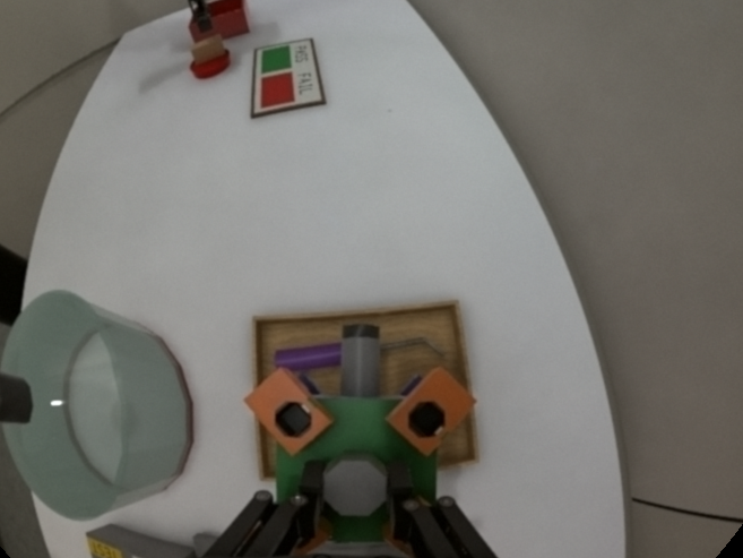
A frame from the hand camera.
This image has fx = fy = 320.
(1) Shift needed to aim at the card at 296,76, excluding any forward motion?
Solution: Left: 7.8 centimetres, up: 29.8 centimetres
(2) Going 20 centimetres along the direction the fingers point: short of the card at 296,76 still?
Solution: Yes
